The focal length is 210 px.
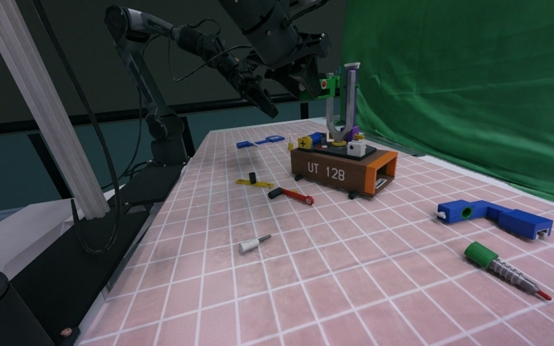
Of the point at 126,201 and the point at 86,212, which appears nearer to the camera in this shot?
the point at 86,212

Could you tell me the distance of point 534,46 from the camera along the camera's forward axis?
0.38 m

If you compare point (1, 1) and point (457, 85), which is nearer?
point (1, 1)

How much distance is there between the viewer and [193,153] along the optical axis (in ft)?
6.90

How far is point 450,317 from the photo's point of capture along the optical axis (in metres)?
0.20

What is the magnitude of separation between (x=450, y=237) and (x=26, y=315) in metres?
0.47

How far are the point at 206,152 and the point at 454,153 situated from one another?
0.77 meters

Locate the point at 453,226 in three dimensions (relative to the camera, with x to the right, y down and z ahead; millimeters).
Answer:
(263, 79, 317)

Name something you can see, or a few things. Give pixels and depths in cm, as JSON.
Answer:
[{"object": "box", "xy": [349, 180], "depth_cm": 41.6}, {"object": "flat yellow bar", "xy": [251, 181], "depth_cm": 50.4}, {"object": "pin", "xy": [245, 244], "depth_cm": 29.7}, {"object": "screw", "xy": [481, 255], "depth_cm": 24.2}, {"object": "plate", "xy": [354, 148], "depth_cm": 40.7}]

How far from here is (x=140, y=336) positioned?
211 millimetres

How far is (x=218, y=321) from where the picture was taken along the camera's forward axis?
8.54 inches

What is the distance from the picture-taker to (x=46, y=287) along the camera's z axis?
271 mm

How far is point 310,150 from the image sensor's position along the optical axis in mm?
478

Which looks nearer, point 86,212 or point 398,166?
point 86,212

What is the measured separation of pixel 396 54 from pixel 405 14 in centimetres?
10.6

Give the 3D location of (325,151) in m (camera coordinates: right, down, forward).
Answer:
(0.104, -0.047, 0.456)

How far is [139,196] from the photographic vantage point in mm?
503

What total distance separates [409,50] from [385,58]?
10.8 cm
